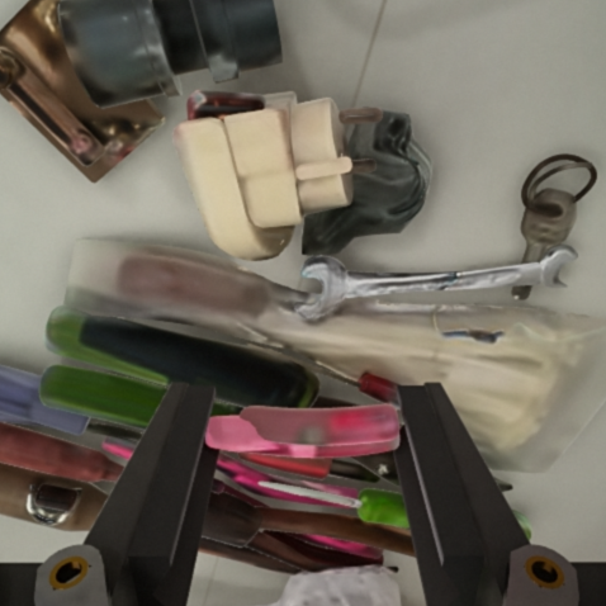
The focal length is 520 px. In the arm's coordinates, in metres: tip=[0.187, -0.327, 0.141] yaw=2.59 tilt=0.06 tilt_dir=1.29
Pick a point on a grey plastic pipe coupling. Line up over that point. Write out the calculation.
Grey plastic pipe coupling: pixel (230, 19)
Where the gripper would land: (302, 279)
Offset right in the picture ≈ -0.022 m
Offset up in the picture ≈ 0.098 m
Picture right, in the arm's axes = (cos(yaw), sin(yaw)) = (cos(2.59), sin(2.59)) = (-0.852, 0.524)
Picture up, in the arm's axes = (-sin(yaw), cos(yaw)) = (-0.524, -0.852)
Move = offset right · picture right + offset up · picture up = -0.022 · (-0.852, 0.524) + 0.098 · (-0.524, -0.852) = (-0.033, -0.095) m
Goal = tip + move = (0.187, -0.327) + (-0.033, -0.095) = (0.154, -0.422) m
Distance to move = √((-0.033)² + (-0.095)²) = 0.101 m
Lined up to begin with (within 0.02 m)? 0.101 ≥ 0.02, so no
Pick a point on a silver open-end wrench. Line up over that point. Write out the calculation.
Silver open-end wrench: pixel (553, 259)
Where the gripper would land: (302, 279)
Offset right in the picture ≈ 0.104 m
Offset up in the picture ≈ 0.011 m
Picture right, in the arm's axes = (cos(yaw), sin(yaw)) = (cos(2.59), sin(2.59)) = (-0.852, 0.524)
Picture up, in the arm's axes = (-sin(yaw), cos(yaw)) = (-0.524, -0.852)
Move = offset right · picture right + offset up · picture up = 0.104 · (-0.852, 0.524) + 0.011 · (-0.524, -0.852) = (-0.094, 0.045) m
Goal = tip + move = (0.187, -0.327) + (-0.094, 0.045) = (0.093, -0.282) m
Distance to move = √((-0.094)² + 0.045²) = 0.104 m
Lined up to begin with (within 0.02 m)? 0.104 ≥ 0.02, so no
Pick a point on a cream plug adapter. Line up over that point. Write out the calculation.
Cream plug adapter: pixel (287, 143)
Where the gripper would land: (302, 279)
Offset right in the picture ≈ -0.005 m
Offset up in the picture ≈ 0.066 m
Picture right, in the arm's axes = (cos(yaw), sin(yaw)) = (cos(2.59), sin(2.59)) = (-0.852, 0.524)
Picture up, in the arm's axes = (-sin(yaw), cos(yaw)) = (-0.524, -0.852)
Move = offset right · picture right + offset up · picture up = -0.005 · (-0.852, 0.524) + 0.066 · (-0.524, -0.852) = (-0.030, -0.059) m
Goal = tip + move = (0.187, -0.327) + (-0.030, -0.059) = (0.157, -0.386) m
Distance to move = √((-0.030)² + (-0.059)²) = 0.066 m
Lined up to begin with (within 0.02 m)? 0.066 ≥ 0.02, so no
